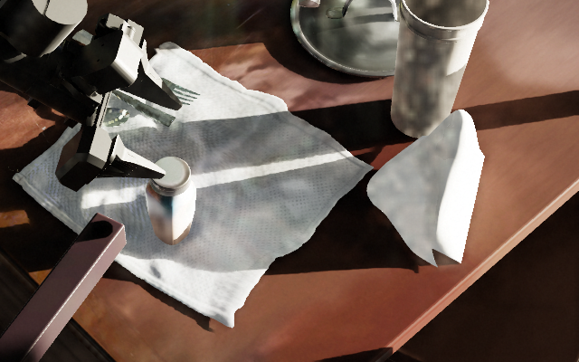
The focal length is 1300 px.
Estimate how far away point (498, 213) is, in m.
1.450
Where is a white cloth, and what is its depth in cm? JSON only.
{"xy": [442, 206], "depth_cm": 139.1}
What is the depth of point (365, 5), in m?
1.615
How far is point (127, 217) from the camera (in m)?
1.414
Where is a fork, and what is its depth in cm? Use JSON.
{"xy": [167, 83], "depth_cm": 153.0}
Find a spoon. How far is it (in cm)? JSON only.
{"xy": [147, 109], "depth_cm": 150.3}
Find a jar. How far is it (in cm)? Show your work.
Location: (169, 218)
Endpoints: (148, 213), (194, 212)
Span in pixels = sqrt((194 - 148)**2 + (213 - 212)**2) = 46 px
True span ~ 4.8 cm
Depth = focal length * true span / span in pixels = 1300 * 4.8 / 46 = 135.7 cm
